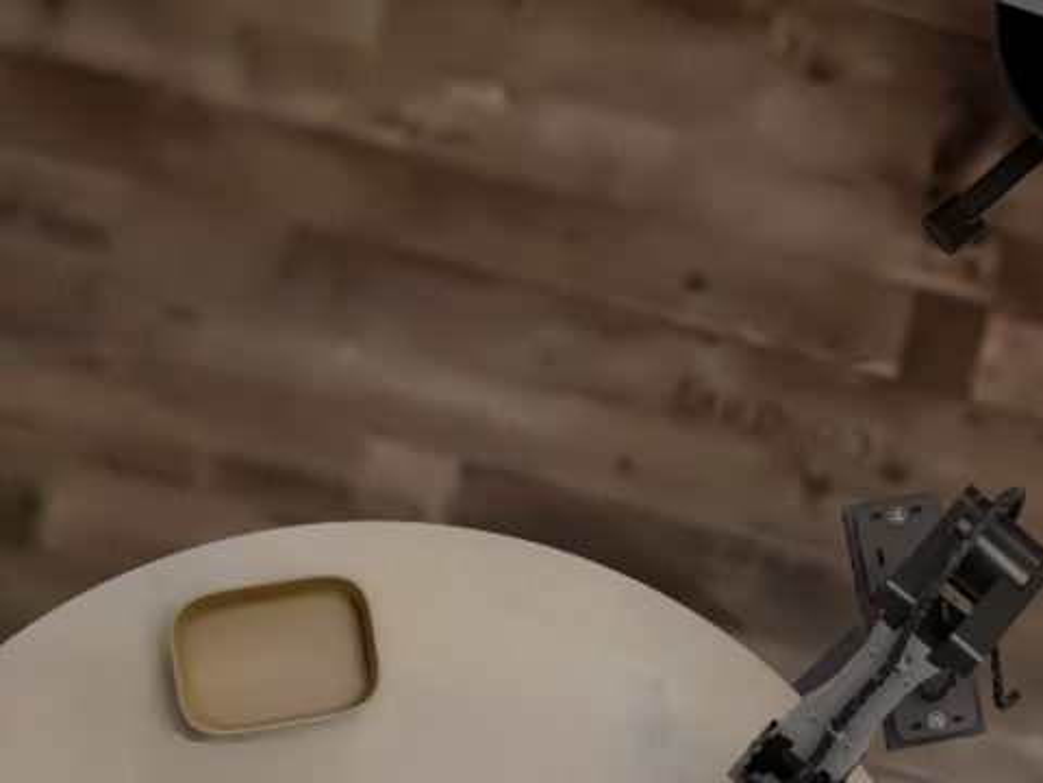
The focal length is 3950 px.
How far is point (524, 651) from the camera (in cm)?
330.8
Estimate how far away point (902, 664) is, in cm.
293.3
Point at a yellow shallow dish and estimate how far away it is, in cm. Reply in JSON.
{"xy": [274, 627], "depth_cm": 329.1}
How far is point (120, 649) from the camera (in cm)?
327.8
